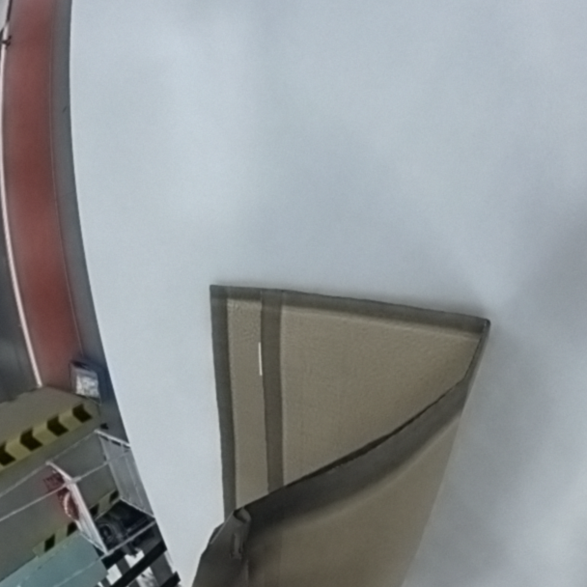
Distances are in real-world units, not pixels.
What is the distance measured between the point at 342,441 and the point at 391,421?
0.151 feet

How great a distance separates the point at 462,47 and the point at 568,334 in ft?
0.626

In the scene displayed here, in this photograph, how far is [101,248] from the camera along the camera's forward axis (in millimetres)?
354

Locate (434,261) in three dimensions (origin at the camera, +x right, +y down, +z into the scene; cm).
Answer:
(8.9, -2.3, 22.0)

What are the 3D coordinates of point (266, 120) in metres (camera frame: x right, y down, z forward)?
(-0.017, -0.129, 0.250)

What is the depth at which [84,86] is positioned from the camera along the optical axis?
32.6 centimetres

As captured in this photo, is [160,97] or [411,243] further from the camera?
[160,97]

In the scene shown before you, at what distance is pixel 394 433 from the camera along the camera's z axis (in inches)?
3.43

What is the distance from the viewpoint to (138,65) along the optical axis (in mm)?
289

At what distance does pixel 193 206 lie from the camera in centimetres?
29.2

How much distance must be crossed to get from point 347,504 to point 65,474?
192.9 cm

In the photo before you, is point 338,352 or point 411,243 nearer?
point 411,243

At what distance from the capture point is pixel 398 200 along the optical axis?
0.733ft

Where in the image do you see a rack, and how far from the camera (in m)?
[117,457], 1.549 m

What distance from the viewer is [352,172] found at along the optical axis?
0.762 feet

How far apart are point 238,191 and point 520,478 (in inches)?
11.96

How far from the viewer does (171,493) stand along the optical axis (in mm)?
393

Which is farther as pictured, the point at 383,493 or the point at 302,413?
the point at 302,413

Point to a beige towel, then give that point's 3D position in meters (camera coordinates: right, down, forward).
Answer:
[334,438], at (0.034, 0.113, 0.269)
